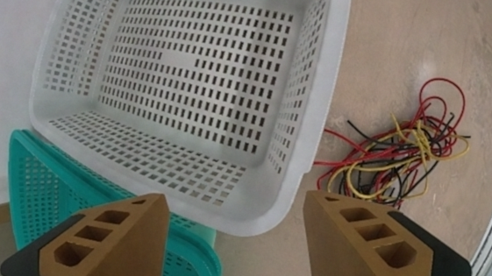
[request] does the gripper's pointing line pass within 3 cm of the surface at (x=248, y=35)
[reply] no
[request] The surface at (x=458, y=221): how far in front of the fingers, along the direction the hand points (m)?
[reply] approx. 0.050 m
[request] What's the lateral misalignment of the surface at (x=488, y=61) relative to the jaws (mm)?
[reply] right: 356 mm
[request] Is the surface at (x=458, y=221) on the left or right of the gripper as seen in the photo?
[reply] right
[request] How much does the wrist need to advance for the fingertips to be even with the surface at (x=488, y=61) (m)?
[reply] approx. 0.140 m
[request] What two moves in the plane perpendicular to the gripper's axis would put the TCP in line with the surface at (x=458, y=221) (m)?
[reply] right: 0.298 m, down: 0.135 m
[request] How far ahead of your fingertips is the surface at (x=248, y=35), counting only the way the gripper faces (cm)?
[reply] approx. 21.0 cm
